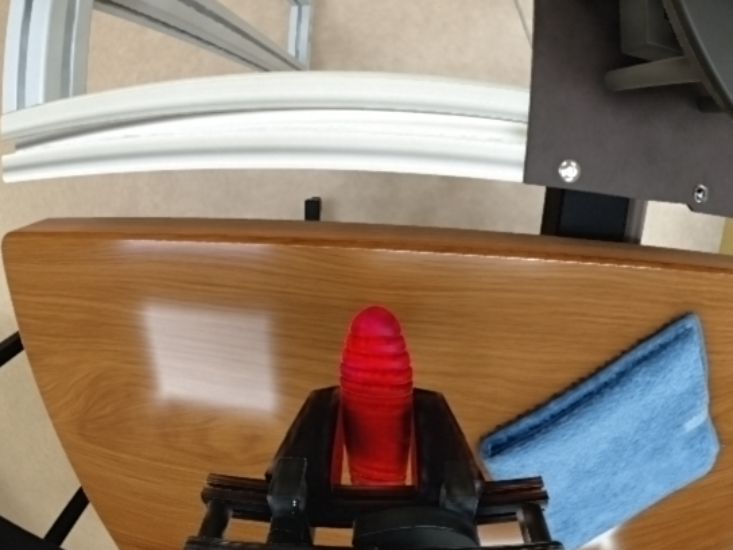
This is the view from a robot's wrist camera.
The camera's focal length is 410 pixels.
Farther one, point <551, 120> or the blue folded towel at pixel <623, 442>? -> The blue folded towel at pixel <623, 442>
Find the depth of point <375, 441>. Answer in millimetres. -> 131 mm
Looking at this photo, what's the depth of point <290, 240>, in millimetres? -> 185 mm
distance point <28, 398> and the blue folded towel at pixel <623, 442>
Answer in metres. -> 1.698 m
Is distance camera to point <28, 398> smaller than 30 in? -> Nope
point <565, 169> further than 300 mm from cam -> Nope
